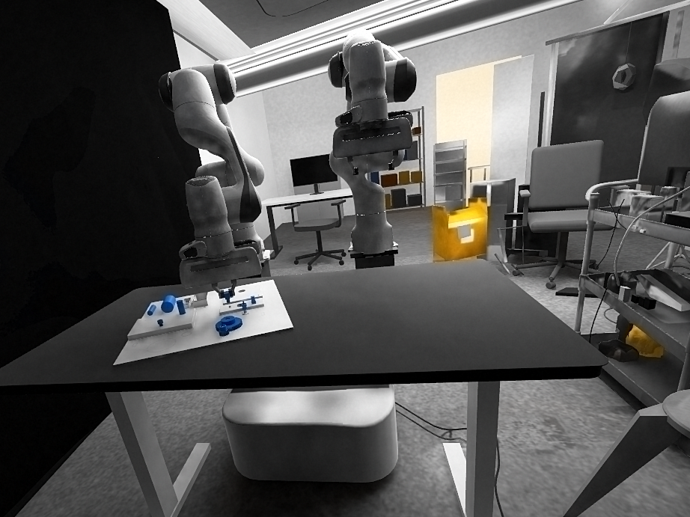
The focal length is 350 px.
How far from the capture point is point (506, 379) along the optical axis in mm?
582

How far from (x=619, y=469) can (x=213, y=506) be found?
1247 millimetres

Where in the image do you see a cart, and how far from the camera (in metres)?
[672,331], 1.444 metres

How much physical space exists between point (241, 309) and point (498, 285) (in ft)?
2.123

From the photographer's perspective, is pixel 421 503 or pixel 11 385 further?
pixel 421 503

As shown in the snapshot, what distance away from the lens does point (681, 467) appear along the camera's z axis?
126.0 centimetres

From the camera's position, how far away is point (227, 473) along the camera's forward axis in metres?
1.277

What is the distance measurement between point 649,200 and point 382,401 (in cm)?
127.6

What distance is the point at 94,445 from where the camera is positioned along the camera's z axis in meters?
1.450

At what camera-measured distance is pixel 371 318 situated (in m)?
0.789

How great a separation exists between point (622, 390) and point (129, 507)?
208.9 centimetres

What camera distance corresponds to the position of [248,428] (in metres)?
1.135

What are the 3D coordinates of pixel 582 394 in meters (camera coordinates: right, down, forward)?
(1.026, 0.614, 1.642)

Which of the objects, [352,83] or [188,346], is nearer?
[188,346]

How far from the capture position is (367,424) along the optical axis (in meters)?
1.126

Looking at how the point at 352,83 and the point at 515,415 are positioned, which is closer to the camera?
the point at 352,83

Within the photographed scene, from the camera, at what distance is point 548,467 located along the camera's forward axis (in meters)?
1.275

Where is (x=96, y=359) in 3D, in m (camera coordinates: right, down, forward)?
(-0.554, 0.225, 0.695)
